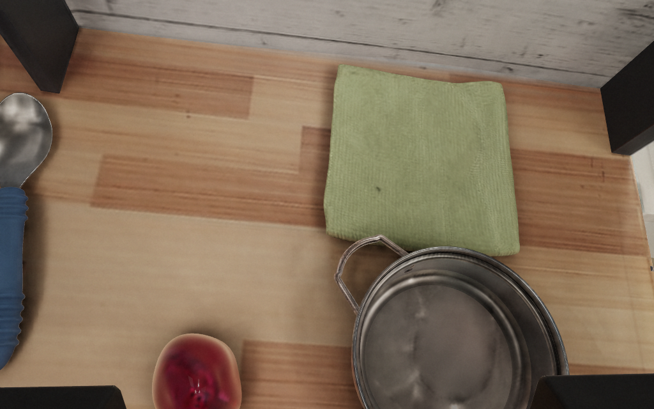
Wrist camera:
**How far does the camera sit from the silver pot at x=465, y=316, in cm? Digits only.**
24.2

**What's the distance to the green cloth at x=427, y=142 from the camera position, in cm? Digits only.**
26.9

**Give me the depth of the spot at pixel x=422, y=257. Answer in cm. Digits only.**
22.3

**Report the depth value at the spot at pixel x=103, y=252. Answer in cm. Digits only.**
23.5

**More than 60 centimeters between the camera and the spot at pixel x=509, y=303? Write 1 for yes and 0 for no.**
0

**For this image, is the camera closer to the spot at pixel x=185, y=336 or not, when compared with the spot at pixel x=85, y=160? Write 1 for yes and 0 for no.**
1

